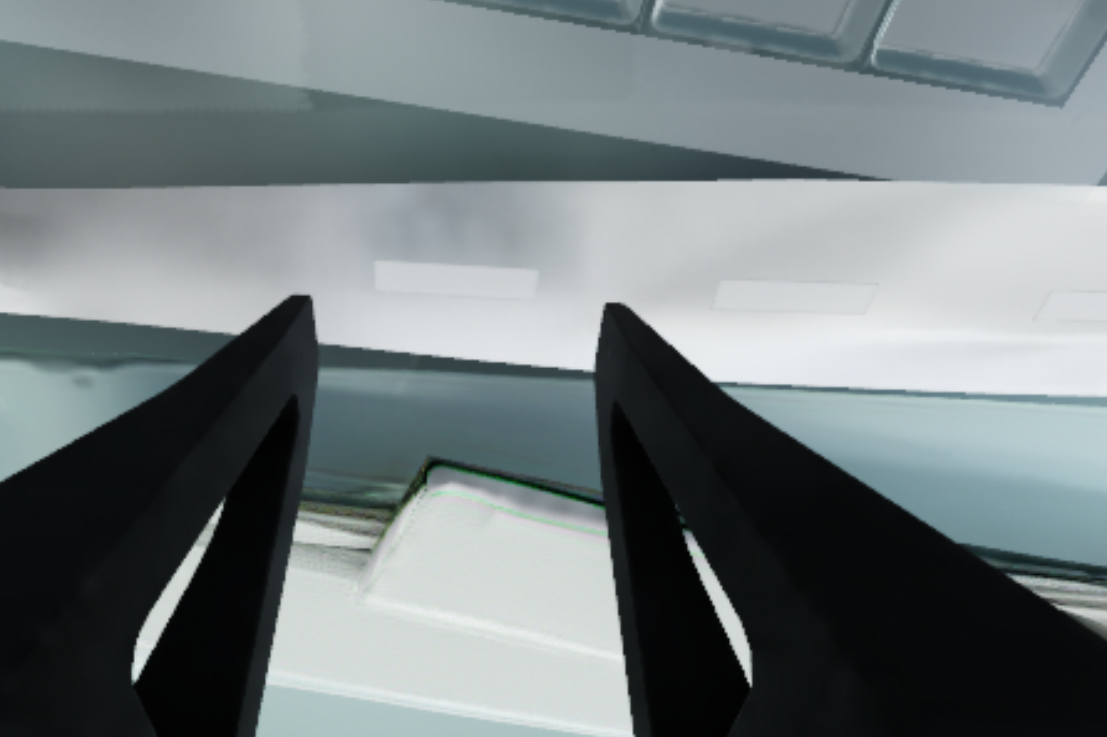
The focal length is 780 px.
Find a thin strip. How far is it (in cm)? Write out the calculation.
Location: (835, 303)
Edges: (715, 293), (873, 299)
Size in pixels = √((873 − 715)² + (299 − 293)²) = 158 px
True size ≈ 2.6 cm
Depth = focal length × true size ÷ size in pixels = 780 × 2.6 ÷ 158 = 12.8 cm
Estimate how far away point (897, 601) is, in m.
0.052
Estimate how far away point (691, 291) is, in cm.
12.7
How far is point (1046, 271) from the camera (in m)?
0.126
